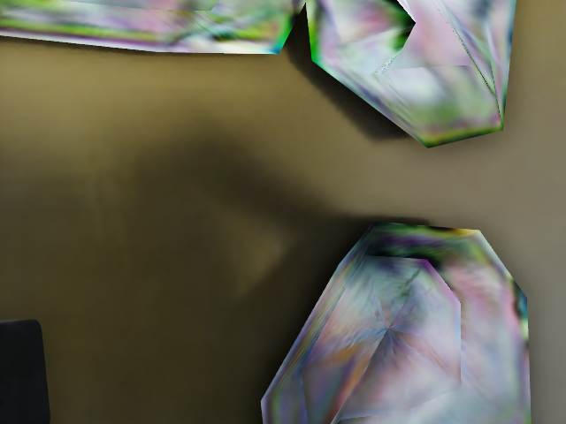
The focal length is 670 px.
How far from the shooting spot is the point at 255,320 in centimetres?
13.1

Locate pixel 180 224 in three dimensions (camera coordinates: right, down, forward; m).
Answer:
(-0.020, 0.003, 0.133)

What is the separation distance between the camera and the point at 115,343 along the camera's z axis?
0.429 ft

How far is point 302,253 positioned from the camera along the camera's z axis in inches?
5.19

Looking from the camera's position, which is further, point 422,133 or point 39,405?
point 422,133

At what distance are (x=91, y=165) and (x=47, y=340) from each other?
35 millimetres

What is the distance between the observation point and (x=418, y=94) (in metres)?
0.124

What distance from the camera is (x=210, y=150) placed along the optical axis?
0.440ft

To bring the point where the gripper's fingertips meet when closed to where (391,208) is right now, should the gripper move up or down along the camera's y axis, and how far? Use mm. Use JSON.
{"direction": "up", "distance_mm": 18}

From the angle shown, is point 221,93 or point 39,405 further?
point 221,93

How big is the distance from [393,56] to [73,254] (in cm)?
7.2

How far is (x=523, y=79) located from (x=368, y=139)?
1.32 inches

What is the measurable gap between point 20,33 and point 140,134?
29 millimetres

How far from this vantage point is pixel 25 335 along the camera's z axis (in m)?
0.072

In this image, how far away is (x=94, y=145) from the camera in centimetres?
13.5

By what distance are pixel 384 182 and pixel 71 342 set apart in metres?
0.069

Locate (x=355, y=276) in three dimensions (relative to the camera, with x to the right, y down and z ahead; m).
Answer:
(0.013, 0.011, 0.118)

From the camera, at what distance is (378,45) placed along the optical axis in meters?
0.119

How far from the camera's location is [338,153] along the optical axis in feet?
0.439

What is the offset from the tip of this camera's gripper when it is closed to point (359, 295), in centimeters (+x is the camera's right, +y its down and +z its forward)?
(0.7, -0.3, 3.6)

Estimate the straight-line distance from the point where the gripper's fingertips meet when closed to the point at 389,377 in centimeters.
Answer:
4.1

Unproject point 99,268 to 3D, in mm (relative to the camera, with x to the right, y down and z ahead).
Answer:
(-36, 11, 132)

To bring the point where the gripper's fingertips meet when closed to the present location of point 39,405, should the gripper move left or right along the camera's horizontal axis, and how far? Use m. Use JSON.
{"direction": "left", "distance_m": 0.035}

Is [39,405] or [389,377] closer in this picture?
[39,405]
